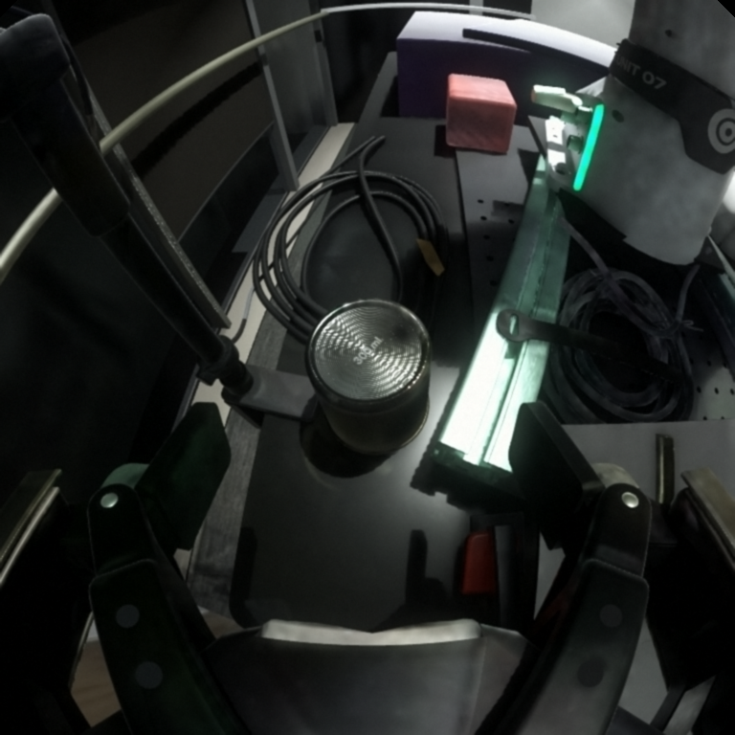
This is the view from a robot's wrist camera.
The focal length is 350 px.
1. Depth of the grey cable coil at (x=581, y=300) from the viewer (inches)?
7.8
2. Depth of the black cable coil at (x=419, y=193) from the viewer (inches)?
11.8
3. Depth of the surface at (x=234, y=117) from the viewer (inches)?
42.8
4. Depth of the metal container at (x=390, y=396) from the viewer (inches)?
5.7
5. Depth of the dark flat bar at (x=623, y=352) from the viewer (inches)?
6.6
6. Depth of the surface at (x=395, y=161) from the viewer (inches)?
13.5
